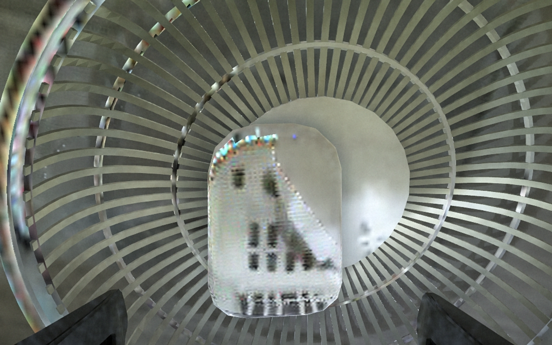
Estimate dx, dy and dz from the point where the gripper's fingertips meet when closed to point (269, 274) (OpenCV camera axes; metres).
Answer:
(-0.001, 0.004, 0.048)

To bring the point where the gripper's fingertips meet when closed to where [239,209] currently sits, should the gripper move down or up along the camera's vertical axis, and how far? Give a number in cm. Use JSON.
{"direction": "up", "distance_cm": 2.6}

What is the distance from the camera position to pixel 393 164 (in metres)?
0.156

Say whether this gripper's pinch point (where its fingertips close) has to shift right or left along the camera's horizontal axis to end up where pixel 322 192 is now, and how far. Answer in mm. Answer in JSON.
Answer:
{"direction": "right", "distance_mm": 21}

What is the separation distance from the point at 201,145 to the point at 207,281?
0.069m

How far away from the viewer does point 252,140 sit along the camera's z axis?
0.130 meters

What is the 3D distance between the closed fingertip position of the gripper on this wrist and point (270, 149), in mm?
58

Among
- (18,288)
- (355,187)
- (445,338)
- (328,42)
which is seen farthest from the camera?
(355,187)

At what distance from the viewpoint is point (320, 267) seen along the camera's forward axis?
15.0cm

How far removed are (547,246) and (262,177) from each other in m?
0.127

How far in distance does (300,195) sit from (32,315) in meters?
0.101

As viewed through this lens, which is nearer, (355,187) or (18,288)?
(18,288)

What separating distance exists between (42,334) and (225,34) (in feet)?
0.357

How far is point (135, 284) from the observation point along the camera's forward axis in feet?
0.510

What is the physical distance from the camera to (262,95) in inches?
5.64

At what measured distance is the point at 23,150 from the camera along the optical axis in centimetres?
10.4

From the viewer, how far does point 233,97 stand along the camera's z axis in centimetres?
14.2

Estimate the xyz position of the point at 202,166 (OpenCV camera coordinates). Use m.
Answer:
(-0.033, -0.003, 0.152)

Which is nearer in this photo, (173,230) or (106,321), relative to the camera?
(106,321)

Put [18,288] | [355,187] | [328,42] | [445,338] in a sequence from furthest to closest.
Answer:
[355,187]
[328,42]
[18,288]
[445,338]

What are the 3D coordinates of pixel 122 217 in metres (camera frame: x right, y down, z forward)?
(-0.067, 0.020, 0.149)

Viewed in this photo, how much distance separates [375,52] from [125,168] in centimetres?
11.4

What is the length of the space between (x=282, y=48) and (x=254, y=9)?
1.8 centimetres

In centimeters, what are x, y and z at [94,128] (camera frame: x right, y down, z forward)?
(-6.8, -1.6, 12.9)

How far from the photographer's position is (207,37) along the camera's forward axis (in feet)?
0.425

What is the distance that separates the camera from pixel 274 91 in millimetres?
143
